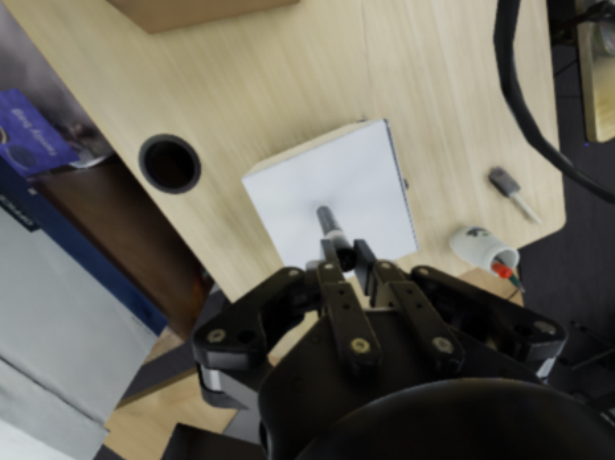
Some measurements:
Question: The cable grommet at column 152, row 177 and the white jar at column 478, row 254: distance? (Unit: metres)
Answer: about 0.555 metres

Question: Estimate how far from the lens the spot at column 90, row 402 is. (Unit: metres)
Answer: about 0.423 metres

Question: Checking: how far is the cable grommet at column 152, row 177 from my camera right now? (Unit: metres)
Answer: about 0.413 metres

